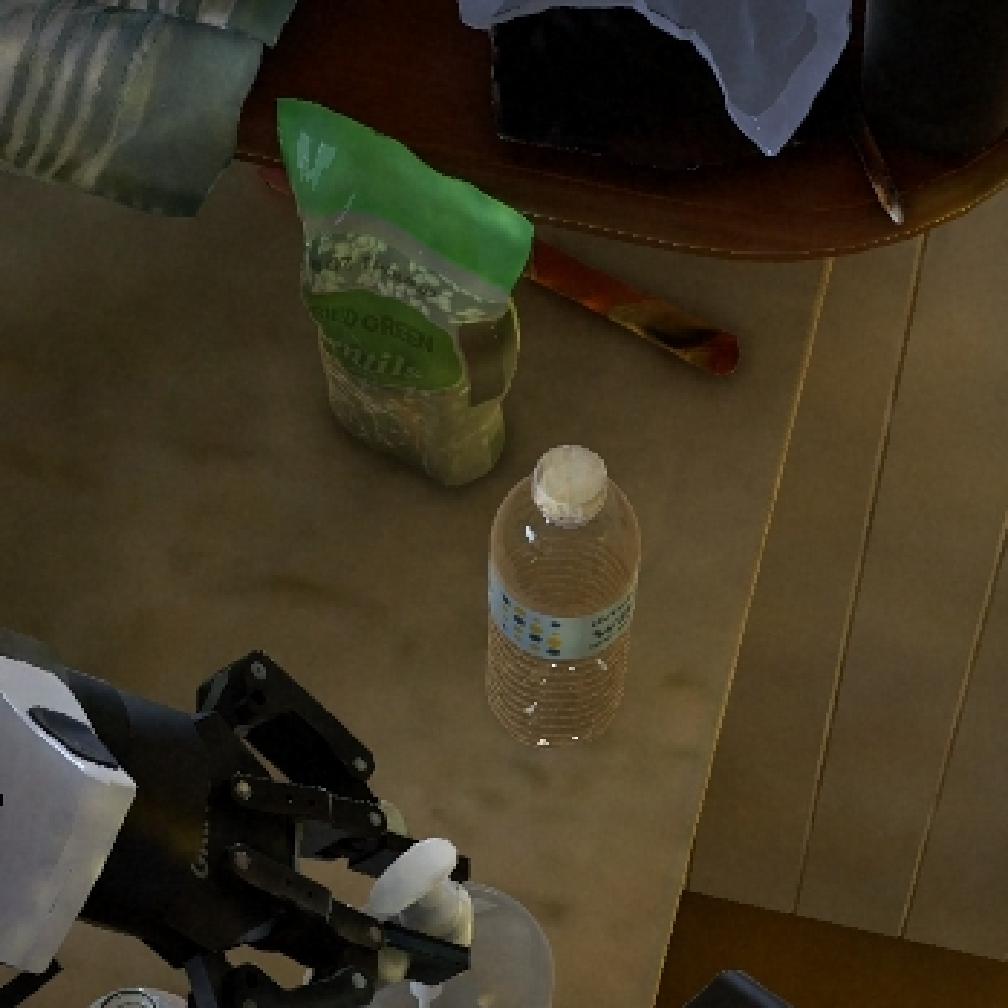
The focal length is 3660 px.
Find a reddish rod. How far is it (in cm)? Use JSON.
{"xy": [694, 342], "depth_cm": 170.3}
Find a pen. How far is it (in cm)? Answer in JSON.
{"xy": [879, 180], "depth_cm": 157.5}
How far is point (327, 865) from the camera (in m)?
1.576
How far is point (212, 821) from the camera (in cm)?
115.8
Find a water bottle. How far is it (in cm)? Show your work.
Pixel: (581, 631)
Edges: (491, 609), (632, 614)
Size in pixels = sqrt((632 - 491)^2 + (614 - 609)^2) = 141 px
True size ≈ 5.8 cm
Distance from the camera = focal length * true size / size in pixels = 3660 * 5.8 / 141 = 150.6 cm
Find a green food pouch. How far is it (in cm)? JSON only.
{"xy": [431, 284], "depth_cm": 153.4}
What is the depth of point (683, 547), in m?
1.663
